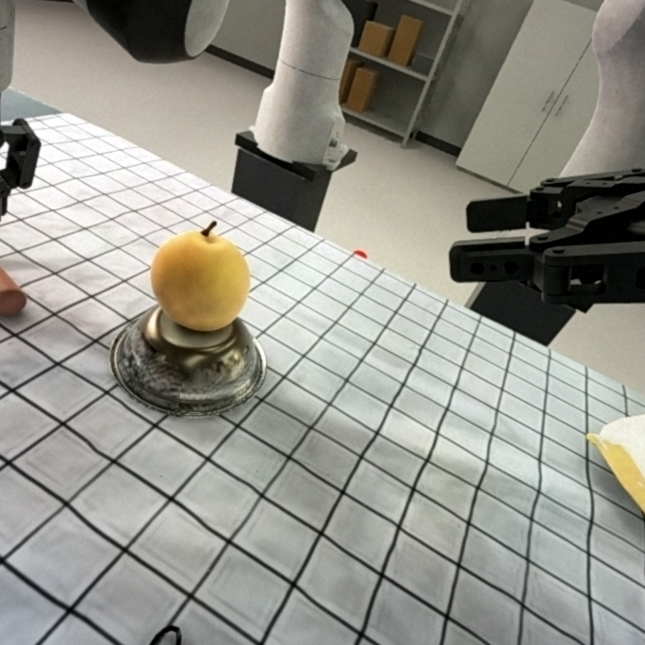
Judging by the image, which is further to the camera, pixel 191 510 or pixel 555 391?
pixel 555 391

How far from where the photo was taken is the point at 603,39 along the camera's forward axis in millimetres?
552

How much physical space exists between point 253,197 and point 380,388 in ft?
1.82

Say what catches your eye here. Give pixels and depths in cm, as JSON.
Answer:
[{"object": "wooden stick", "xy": [14, 299], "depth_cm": 36.0}, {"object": "steel bowl", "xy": [139, 363], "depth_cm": 34.1}, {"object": "yellow pear", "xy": [191, 262], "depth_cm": 31.3}]

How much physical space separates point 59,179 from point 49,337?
29.1cm

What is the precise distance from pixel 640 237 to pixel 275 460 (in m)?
0.27

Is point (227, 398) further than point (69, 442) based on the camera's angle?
Yes

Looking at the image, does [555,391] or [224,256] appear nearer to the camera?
[224,256]

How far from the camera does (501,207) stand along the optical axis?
0.975ft

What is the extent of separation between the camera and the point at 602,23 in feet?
1.81

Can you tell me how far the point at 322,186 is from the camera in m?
0.89

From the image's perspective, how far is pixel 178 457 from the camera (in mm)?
312

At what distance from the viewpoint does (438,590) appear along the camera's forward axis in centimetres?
29.2

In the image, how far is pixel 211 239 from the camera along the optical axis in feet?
1.10

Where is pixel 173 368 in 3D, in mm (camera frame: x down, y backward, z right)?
(35, -334, -114)

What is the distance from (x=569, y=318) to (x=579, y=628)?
1.660ft

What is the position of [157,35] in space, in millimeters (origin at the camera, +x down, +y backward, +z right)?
(-184, -287, -106)

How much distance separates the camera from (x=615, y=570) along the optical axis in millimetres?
346
